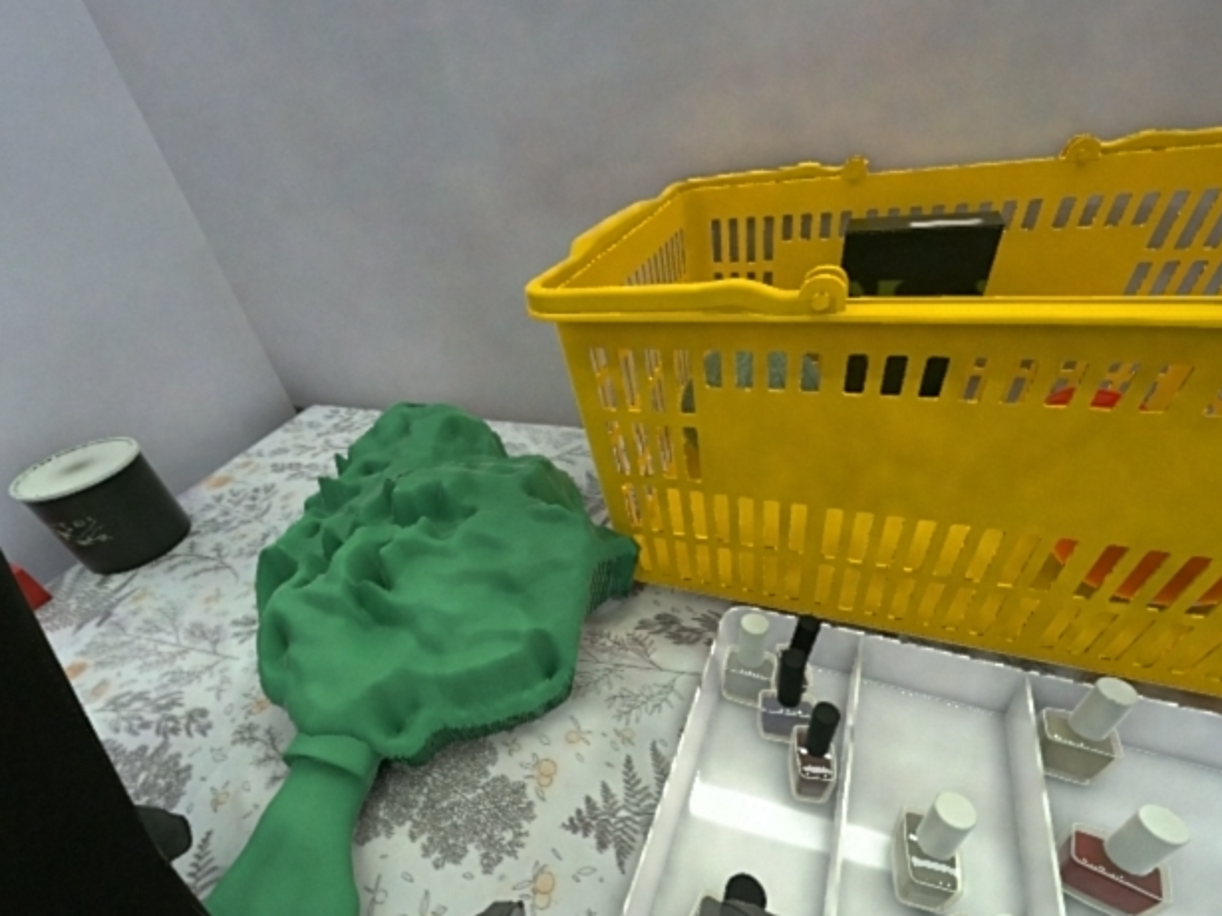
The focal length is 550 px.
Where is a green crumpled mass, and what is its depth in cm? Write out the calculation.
Position in the image: (461, 551)
Edges: (313, 758), (543, 455)
Size in pixels = √((543 − 313)² + (758 − 455)²) = 380 px
Real size ≈ 26.4 cm
Depth = focal length × real size ÷ size in pixels = 550 × 26.4 ÷ 380 = 38.2 cm
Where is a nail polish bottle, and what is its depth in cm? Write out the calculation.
Position in the image: (918, 869)
Edges: (890, 859), (963, 859)
Size in pixels = 963 − 890 = 73 px
Real size ≈ 3.1 cm
Depth = focal length × real size ÷ size in pixels = 550 × 3.1 ÷ 73 = 23.4 cm
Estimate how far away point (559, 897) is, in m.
0.28
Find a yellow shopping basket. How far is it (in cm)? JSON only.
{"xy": [954, 539], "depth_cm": 41.4}
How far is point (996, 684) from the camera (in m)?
0.30
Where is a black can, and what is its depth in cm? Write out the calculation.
Position in the image: (144, 523)
Edges: (94, 482), (131, 571)
Size in pixels = √((131 − 94)² + (571 − 482)²) = 96 px
Real size ≈ 9.5 cm
Depth = focal length × real size ÷ size in pixels = 550 × 9.5 ÷ 96 = 54.4 cm
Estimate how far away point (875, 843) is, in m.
0.27
